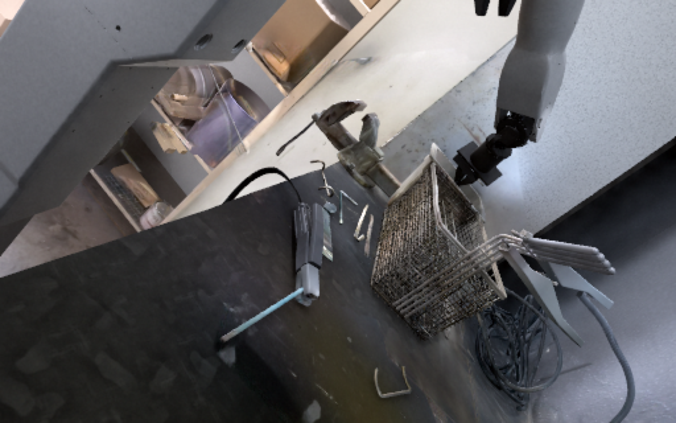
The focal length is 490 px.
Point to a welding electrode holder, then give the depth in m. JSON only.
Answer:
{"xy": [306, 267], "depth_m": 0.600}

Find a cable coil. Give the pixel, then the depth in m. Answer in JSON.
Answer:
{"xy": [494, 311], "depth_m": 1.009}

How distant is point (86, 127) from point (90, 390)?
0.564 metres

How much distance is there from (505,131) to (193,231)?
0.692 meters

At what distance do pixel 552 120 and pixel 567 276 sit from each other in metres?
0.592

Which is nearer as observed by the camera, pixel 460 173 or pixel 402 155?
pixel 460 173

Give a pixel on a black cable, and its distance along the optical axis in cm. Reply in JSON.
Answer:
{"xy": [263, 169], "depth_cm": 78.3}

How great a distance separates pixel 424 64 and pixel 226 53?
73.3 cm

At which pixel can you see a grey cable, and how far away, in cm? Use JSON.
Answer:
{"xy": [629, 397], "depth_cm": 72.3}

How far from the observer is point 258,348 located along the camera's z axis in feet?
1.570

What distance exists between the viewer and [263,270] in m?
0.574

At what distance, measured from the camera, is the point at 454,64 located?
1281 mm

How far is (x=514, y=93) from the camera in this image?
0.933 metres

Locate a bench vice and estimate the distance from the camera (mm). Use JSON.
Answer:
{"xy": [366, 150], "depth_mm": 1092}

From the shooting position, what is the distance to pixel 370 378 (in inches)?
23.52

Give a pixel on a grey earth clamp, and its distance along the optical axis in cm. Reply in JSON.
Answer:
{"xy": [571, 278], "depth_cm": 67.2}

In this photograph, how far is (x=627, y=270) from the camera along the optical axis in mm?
1205

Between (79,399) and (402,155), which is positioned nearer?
(79,399)

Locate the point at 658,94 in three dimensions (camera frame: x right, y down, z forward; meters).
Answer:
(0.696, -0.254, 1.068)

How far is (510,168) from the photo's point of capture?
3.900ft

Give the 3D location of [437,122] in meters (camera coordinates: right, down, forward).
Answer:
(0.250, -0.223, 1.233)

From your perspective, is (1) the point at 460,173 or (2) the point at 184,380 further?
(1) the point at 460,173

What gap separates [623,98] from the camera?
1.091 meters
